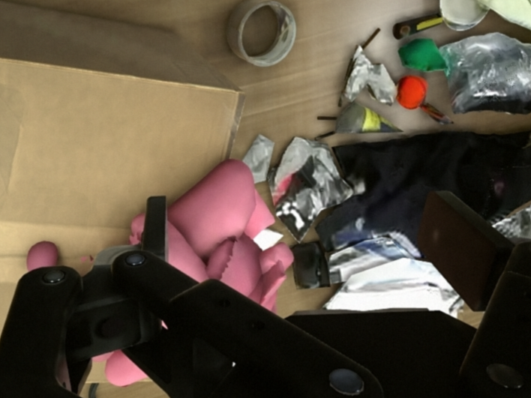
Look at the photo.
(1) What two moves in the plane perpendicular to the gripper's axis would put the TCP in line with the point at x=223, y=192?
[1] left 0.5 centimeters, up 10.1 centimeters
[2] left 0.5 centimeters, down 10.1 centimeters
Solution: 2
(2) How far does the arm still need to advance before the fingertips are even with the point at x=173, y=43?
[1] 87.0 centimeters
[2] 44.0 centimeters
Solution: 2
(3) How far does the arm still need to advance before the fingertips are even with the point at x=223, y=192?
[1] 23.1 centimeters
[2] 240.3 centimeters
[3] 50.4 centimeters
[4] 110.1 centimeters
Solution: 1
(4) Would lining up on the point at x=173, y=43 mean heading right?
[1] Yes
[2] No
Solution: 2
